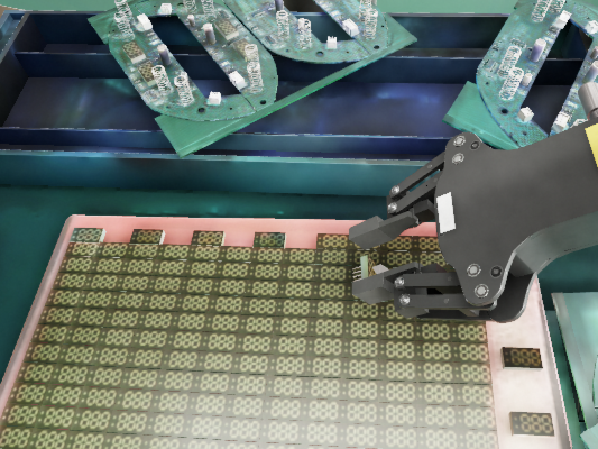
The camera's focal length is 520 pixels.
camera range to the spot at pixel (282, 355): 27 centimeters
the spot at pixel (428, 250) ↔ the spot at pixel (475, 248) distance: 8 centimeters
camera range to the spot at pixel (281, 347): 27 centimeters
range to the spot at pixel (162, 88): 37 centimeters
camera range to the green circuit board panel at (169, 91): 37 centimeters
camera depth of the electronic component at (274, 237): 31 centimeters
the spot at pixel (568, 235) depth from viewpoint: 20 centimeters
